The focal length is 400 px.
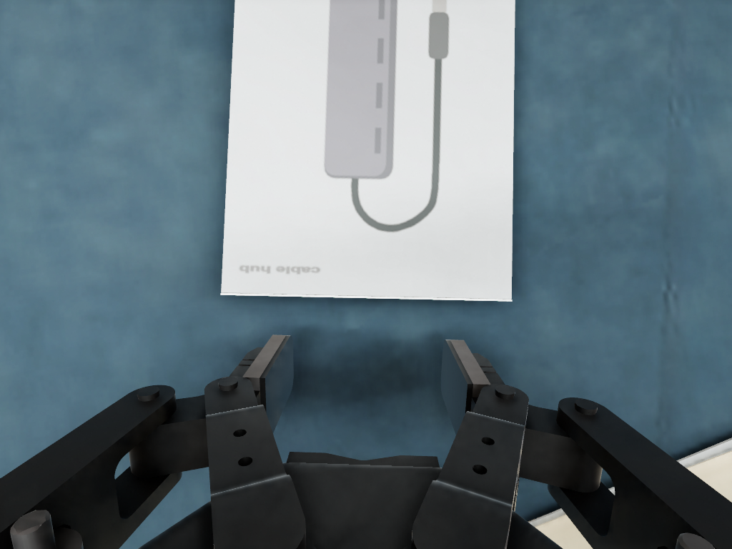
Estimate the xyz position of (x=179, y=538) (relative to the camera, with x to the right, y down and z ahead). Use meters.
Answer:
(-0.029, 0.041, 0.062)

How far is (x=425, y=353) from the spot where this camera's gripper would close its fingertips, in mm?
29

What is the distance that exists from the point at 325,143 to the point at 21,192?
135 millimetres

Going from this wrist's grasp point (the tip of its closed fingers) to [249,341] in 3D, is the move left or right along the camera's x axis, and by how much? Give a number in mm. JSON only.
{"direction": "left", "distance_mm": 49}

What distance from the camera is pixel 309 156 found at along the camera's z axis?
0.154 meters

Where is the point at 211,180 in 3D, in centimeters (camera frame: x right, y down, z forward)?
(-6.6, -4.0, 17.2)

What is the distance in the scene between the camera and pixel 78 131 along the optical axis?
17.4 centimetres

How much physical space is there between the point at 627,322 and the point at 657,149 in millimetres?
74

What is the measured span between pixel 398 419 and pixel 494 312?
59 mm

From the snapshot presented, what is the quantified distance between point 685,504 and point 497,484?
0.034 metres

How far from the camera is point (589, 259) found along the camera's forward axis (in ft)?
0.552

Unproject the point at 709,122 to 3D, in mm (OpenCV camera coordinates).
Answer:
(146, -65, 171)

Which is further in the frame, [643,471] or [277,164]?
[277,164]

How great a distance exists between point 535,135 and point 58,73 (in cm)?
20.9

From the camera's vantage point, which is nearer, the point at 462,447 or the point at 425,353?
the point at 462,447

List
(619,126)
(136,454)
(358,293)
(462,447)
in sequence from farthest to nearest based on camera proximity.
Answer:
(619,126)
(358,293)
(136,454)
(462,447)

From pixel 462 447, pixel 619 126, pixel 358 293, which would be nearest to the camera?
pixel 462 447

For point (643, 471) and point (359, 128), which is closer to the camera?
point (643, 471)

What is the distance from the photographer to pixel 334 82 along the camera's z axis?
0.156 m

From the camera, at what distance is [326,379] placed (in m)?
0.167

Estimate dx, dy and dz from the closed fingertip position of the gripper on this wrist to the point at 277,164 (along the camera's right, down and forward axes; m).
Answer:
(-0.034, -0.076, 0.004)

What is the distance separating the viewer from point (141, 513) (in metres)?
0.093

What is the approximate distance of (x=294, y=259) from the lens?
0.152 m

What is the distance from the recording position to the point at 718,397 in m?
0.164

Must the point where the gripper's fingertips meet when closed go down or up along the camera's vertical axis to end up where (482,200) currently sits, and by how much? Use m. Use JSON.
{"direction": "up", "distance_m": 0.062}

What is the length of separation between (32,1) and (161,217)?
0.375 ft

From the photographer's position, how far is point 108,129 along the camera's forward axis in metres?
0.174
